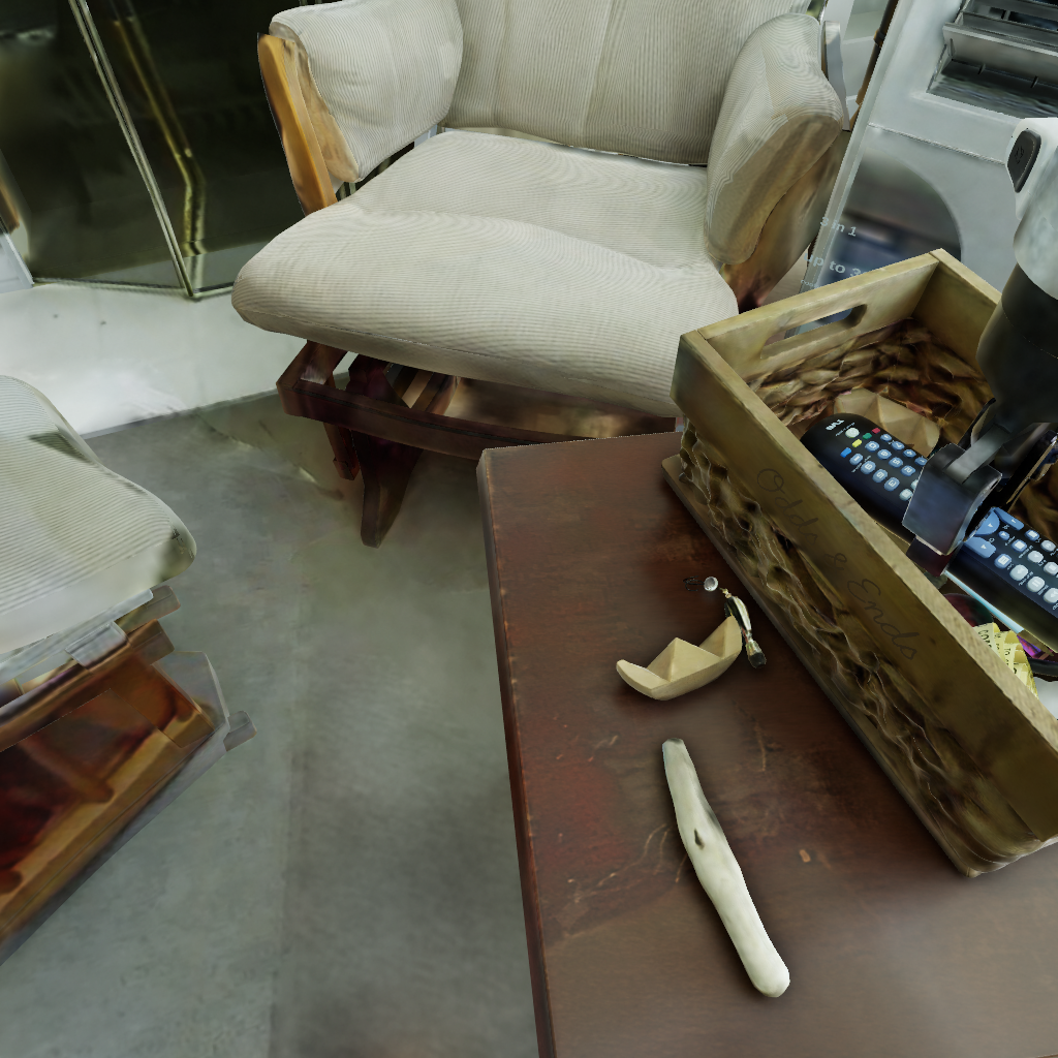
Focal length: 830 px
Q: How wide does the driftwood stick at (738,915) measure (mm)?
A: 20
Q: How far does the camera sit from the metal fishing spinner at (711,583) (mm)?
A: 502
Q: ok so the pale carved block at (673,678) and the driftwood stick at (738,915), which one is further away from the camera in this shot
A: pale carved block
